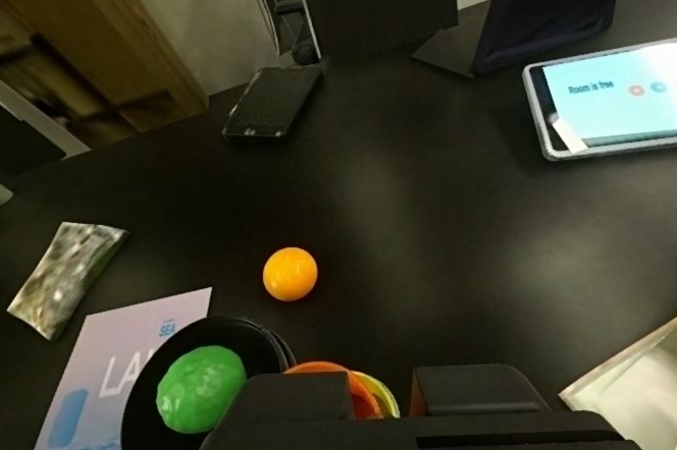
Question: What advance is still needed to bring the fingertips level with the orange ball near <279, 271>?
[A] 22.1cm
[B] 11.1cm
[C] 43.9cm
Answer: A

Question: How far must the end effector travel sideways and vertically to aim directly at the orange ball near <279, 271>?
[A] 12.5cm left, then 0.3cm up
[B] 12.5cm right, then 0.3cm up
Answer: A

